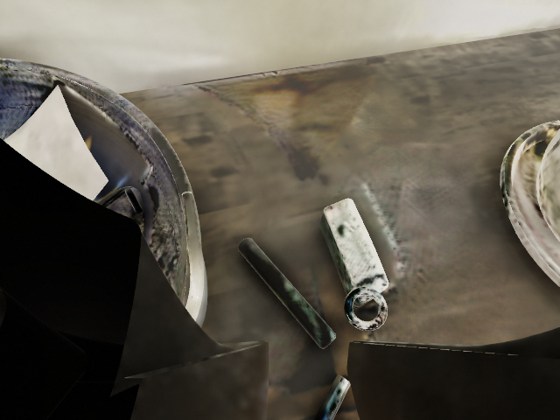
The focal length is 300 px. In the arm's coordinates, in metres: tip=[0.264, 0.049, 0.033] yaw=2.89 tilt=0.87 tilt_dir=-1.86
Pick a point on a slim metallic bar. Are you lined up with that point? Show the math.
Slim metallic bar: pixel (336, 401)
Spot straight below the gripper: (293, 365)
Gap right in the image ~ 0.018 m
Gap up in the image ~ -0.015 m
Image right, in the arm's axes = (cos(yaw), sin(yaw)) = (cos(2.89), sin(2.89)) = (-0.969, 0.249)
Image up, in the arm's axes = (-sin(yaw), cos(yaw)) = (-0.249, -0.969)
Move = gap right * image right + gap up * image up = 0.018 * (-0.969, 0.249) + (-0.015) * (-0.249, -0.969) = (-0.014, 0.019) m
New position = tip + move = (0.264, 0.049) + (-0.014, 0.019) = (0.250, 0.068) m
Distance to move = sqrt((-0.014)**2 + 0.019**2) = 0.024 m
Lined up (within 0.02 m)? 0.024 >= 0.02, so no
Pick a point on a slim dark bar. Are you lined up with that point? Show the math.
Slim dark bar: pixel (249, 248)
Spot straight below the gripper: (293, 365)
Gap right in the image ~ -0.024 m
Gap up in the image ~ 0.057 m
Image right, in the arm's axes = (cos(yaw), sin(yaw)) = (cos(2.89), sin(2.89)) = (-0.969, 0.249)
Image up, in the arm's axes = (-sin(yaw), cos(yaw)) = (-0.249, -0.969)
Move = gap right * image right + gap up * image up = -0.024 * (-0.969, 0.249) + 0.057 * (-0.249, -0.969) = (0.009, -0.061) m
New position = tip + move = (0.264, 0.049) + (0.009, -0.061) = (0.273, -0.012) m
Distance to move = sqrt(0.009**2 + (-0.061)**2) = 0.062 m
Lined up (within 0.02 m)? 0.062 >= 0.02, so no
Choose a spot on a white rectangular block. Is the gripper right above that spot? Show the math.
White rectangular block: pixel (353, 260)
Spot straight below the gripper: (293, 365)
Gap right in the image ~ 0.031 m
Gap up in the image ~ 0.048 m
Image right, in the arm's axes = (cos(yaw), sin(yaw)) = (cos(2.89), sin(2.89)) = (-0.969, 0.249)
Image up, in the arm's axes = (-sin(yaw), cos(yaw)) = (-0.249, -0.969)
Move = gap right * image right + gap up * image up = 0.031 * (-0.969, 0.249) + 0.048 * (-0.249, -0.969) = (-0.042, -0.039) m
New position = tip + move = (0.264, 0.049) + (-0.042, -0.039) = (0.222, 0.010) m
Distance to move = sqrt((-0.042)**2 + (-0.039)**2) = 0.057 m
Lined up (within 0.02 m)? 0.057 >= 0.02, so no
